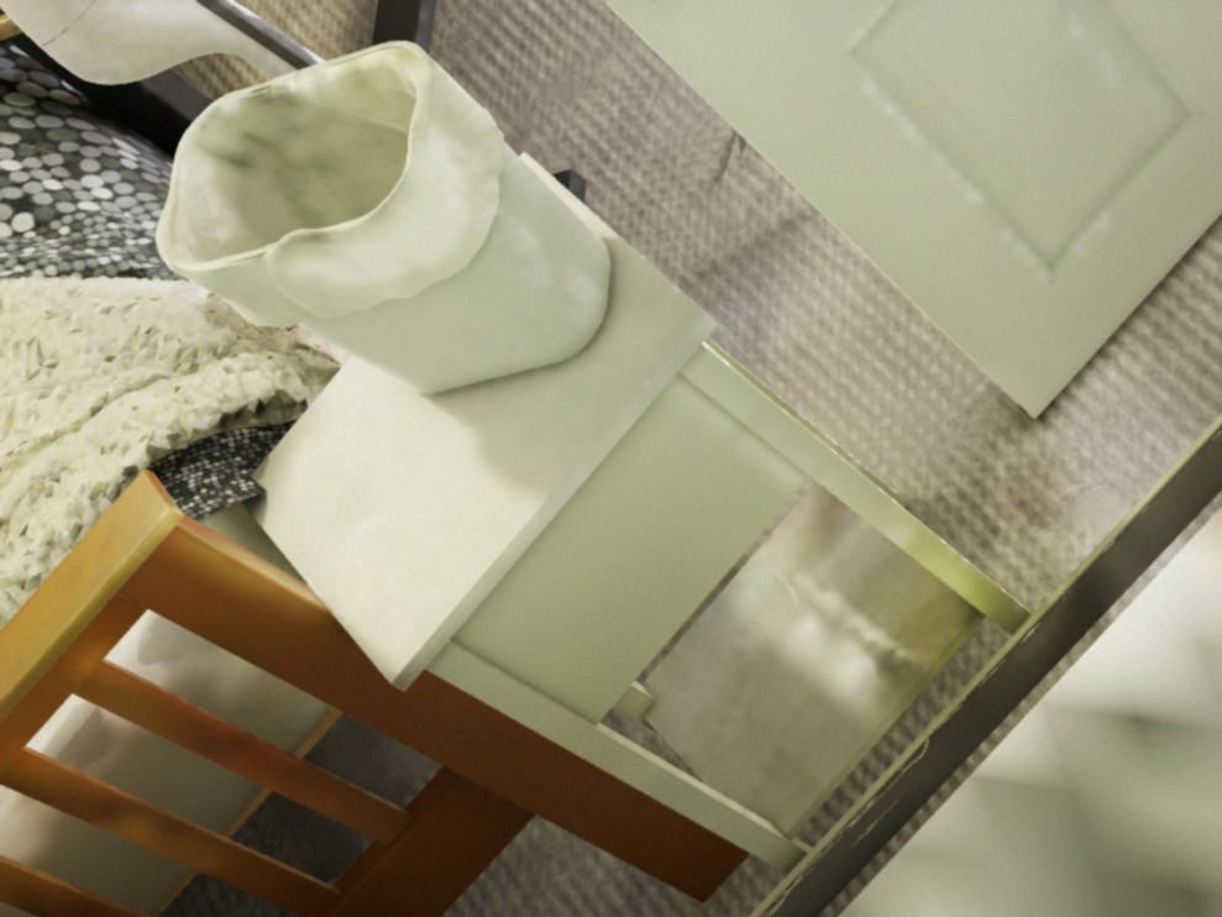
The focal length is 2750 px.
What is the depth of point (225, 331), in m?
2.632
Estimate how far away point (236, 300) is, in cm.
219.4
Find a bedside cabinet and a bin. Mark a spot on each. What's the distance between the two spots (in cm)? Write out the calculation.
Bedside cabinet: at (614, 451), depth ≈ 229.5 cm
Bin: at (341, 202), depth ≈ 232.8 cm
Offset in the image plane ≈ 31.6 cm
Depth offset = 232.8 − 229.5 = 3.3 cm
Straight-line distance = √(offset in the image plane² + depth offset²) = √(31.6² + 3.3²) = 31.8 cm
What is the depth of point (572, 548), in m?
2.330
